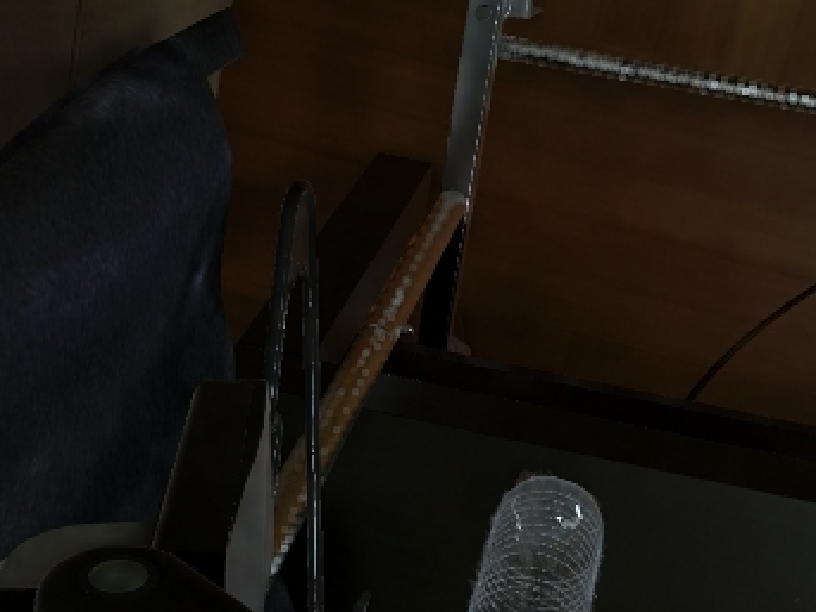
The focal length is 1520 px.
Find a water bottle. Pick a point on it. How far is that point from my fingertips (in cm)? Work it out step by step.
Where the fingertips would meet: at (655, 423), depth ≈ 17.2 cm
Water bottle: at (524, 579), depth ≈ 79.4 cm
Forward = object depth - fingertip depth = 79.4 - 17.2 = 62.2 cm
Right of the fingertips ≈ 1.3 cm
Down from the fingertips ≈ 13.7 cm
Total distance = √(forward² + right² + down²) = √(62.2² + 1.3² + 13.7²) = 63.7 cm
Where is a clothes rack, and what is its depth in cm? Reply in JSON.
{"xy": [427, 251], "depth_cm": 108.9}
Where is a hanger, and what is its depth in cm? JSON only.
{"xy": [300, 251], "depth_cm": 65.4}
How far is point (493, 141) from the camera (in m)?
1.31
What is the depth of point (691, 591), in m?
0.92
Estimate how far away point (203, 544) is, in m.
0.12
